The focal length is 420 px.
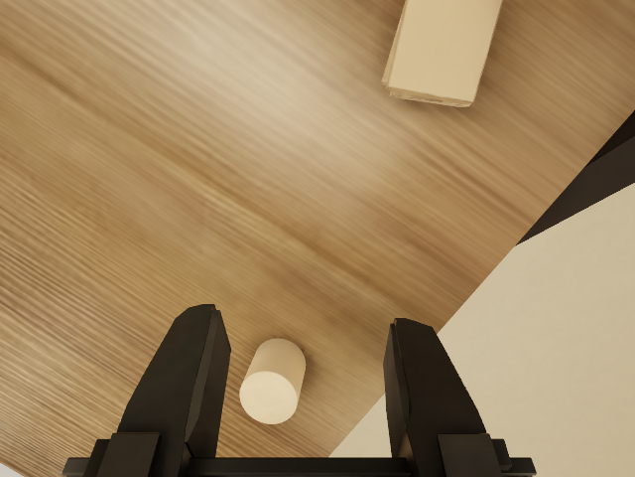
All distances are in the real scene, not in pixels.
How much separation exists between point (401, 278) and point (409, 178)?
49 millimetres

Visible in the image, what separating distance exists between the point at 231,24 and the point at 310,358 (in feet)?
0.545

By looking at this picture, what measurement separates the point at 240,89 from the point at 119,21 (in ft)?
0.201

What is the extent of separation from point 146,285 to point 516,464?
7.52 inches

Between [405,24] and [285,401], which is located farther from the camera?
[285,401]

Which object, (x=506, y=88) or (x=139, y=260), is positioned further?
(x=139, y=260)

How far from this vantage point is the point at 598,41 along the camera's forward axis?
171mm

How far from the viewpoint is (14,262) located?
0.229m

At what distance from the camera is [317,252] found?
20.9cm

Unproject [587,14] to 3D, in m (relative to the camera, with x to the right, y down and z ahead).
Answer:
(0.108, -0.089, 0.169)

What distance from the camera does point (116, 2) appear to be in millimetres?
187

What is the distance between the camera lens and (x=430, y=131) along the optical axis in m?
0.188

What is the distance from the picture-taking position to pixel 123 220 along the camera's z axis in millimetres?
216

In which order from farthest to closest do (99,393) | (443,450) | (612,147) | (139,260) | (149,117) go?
(99,393), (139,260), (149,117), (612,147), (443,450)

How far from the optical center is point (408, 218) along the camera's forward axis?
20.0cm

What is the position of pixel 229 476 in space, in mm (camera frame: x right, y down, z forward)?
(-19, 51, 91)

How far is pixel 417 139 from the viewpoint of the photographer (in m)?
0.189
